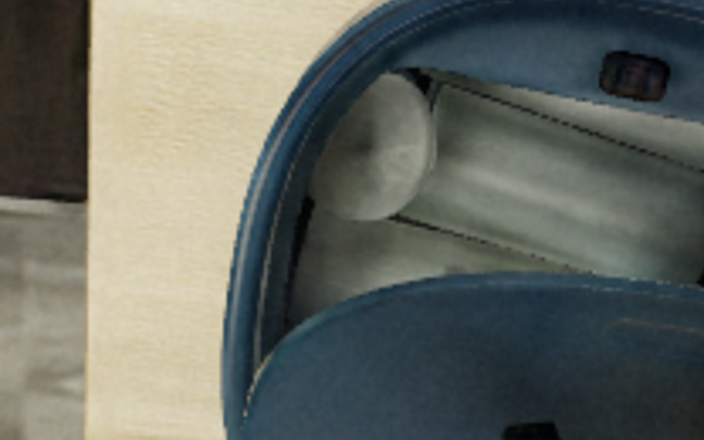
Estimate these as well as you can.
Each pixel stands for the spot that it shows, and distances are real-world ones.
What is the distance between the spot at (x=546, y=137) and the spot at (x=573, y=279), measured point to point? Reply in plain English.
The distance from the spot at (x=546, y=137) to the spot at (x=573, y=279) is 0.163 m.
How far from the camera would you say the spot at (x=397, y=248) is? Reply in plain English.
From the viewpoint of this photo, the spot at (x=397, y=248) is 0.302 m away.
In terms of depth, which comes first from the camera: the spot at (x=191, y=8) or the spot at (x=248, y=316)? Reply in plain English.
Of the spot at (x=191, y=8) and the spot at (x=248, y=316), the one in front from the camera's view is the spot at (x=248, y=316).
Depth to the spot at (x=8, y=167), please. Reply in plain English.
Seen from the camera, the spot at (x=8, y=167) lies at a depth of 1.237 m.
